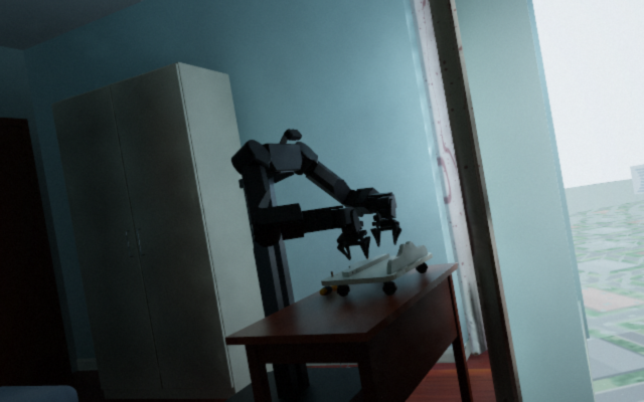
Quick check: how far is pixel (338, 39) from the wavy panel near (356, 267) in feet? A string stretched from pixel (338, 39) to the wavy panel near (356, 267) would measure 5.7 feet.
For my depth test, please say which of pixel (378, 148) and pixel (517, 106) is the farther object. Out of pixel (378, 148) and pixel (517, 106), the one further from the camera is pixel (378, 148).
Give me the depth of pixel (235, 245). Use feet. Pixel (235, 245) lies at roughly 11.0 feet from the camera.
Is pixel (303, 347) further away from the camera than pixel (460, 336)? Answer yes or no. no
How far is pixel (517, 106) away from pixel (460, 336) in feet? A straight line from pixel (517, 106) to pixel (460, 336) would be 3.3 feet long.
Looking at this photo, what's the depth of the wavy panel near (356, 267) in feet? Measured from the camera, the wavy panel near (356, 267) is 6.8 feet away.
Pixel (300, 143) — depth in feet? Pixel (300, 143) appears at a camera distance of 8.1 feet.
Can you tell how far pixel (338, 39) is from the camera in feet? The depth at pixel (338, 39) is 10.7 feet.
